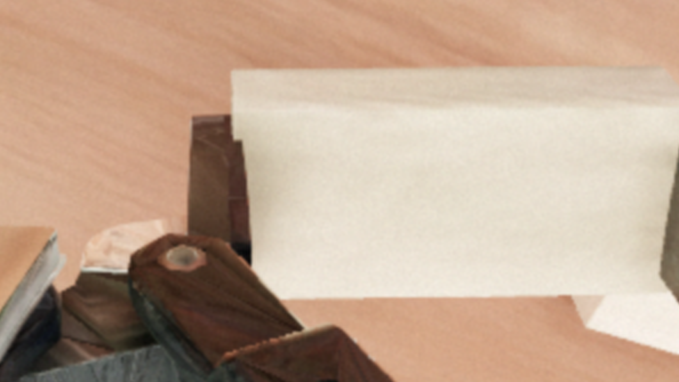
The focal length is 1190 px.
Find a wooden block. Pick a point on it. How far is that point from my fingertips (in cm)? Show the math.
Where the fingertips would meet: pixel (439, 161), depth ≈ 17.1 cm
Wooden block: pixel (568, 136), depth ≈ 15.4 cm
Ahead = object depth − fingertip depth = 15.4 − 17.1 = -1.7 cm
Right of the fingertips ≈ 1.4 cm
Down from the fingertips ≈ -0.4 cm
Distance = √(ahead² + right² + down²) = √((-1.7)² + 1.4² + (-0.4)²) = 2.2 cm
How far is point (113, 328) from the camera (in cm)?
11.9
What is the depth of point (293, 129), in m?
0.15
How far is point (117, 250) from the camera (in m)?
0.13
